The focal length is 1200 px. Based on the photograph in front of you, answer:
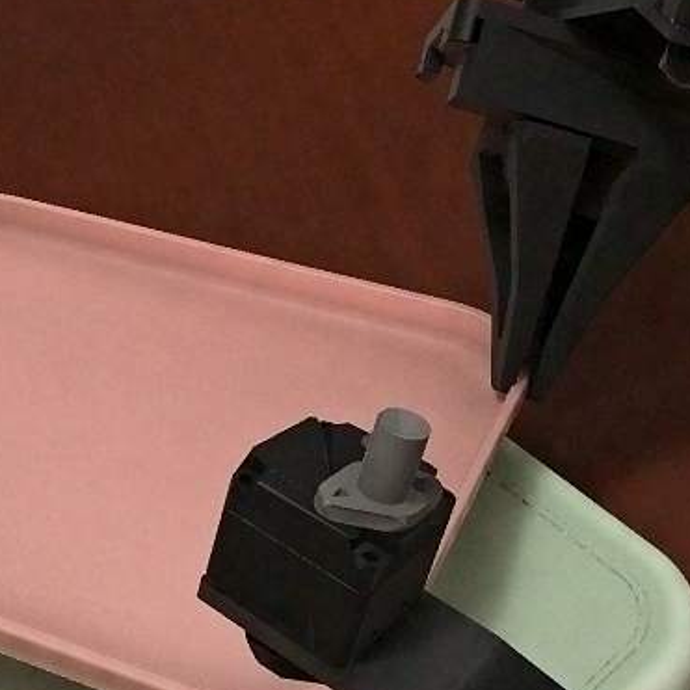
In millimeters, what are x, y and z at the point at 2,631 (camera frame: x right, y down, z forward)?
(-75, 62, 271)

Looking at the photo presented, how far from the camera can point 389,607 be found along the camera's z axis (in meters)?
0.17

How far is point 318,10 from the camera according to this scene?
0.65 metres

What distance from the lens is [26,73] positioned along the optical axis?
63.9cm

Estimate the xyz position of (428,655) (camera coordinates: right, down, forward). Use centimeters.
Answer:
(1.2, 4.4, 17.4)

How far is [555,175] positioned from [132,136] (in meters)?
0.31

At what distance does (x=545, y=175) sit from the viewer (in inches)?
12.64

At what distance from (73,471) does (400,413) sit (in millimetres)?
191

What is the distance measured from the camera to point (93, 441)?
0.34 meters

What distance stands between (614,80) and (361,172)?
0.756ft

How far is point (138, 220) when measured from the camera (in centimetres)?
53.8

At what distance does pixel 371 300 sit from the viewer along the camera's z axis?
39.1cm

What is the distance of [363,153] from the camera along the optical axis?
1.812 feet

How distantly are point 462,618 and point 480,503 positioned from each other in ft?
0.61

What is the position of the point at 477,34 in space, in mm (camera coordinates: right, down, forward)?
(36, -85, 325)

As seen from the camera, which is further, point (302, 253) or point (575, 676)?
point (302, 253)

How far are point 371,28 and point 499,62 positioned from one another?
1.076 ft

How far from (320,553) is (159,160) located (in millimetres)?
431

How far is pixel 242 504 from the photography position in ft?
0.55
